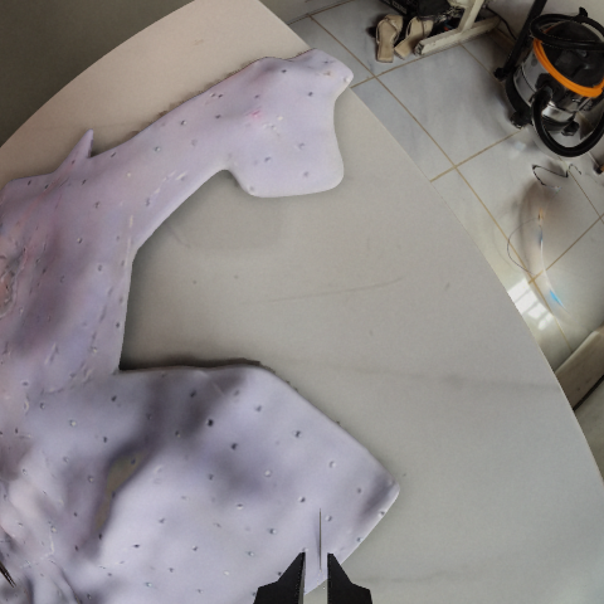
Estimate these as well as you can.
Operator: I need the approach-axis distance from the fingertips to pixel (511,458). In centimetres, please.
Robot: About 3.6 centimetres.
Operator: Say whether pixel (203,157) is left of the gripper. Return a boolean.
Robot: True
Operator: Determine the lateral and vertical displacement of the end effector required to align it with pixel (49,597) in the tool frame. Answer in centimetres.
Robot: To center pixel (49,597) on the tool axis, the gripper moves 17.0 centimetres to the left and 8.3 centimetres down.
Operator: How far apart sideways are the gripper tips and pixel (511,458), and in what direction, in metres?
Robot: Approximately 0.101 metres to the right.
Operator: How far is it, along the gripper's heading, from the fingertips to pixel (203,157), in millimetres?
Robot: Approximately 25 millimetres.
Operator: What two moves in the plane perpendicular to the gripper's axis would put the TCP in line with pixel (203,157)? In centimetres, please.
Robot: Shift 5.8 centimetres to the left and 17.8 centimetres up.
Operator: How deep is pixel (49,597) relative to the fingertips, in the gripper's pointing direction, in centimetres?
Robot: Close to 0.9 centimetres.
